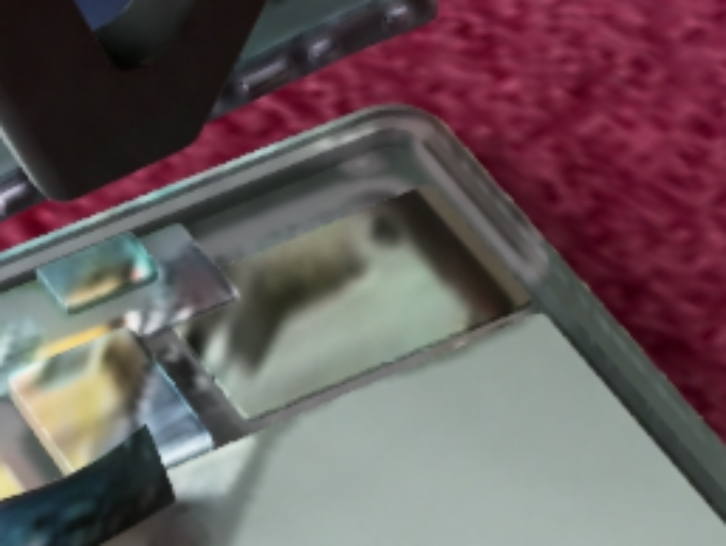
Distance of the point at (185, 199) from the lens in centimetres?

45.1 cm

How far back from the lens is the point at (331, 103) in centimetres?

46.9 cm

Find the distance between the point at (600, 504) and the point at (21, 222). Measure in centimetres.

6.7 cm

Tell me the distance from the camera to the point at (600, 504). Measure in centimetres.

42.5 cm

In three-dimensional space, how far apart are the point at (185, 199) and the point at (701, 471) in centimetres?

5.6 cm

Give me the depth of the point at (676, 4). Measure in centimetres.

48.0 cm

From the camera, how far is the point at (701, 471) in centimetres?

42.9 cm

